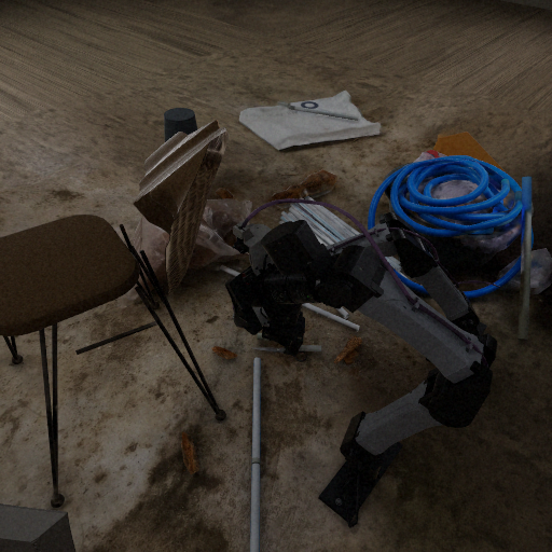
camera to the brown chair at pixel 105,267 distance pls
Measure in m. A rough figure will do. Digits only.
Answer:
0.9
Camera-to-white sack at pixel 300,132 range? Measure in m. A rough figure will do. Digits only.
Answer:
2.2
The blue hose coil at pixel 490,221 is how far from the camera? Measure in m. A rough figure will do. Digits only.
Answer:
1.3
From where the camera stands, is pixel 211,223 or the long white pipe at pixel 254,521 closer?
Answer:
long white pipe at pixel 254,521
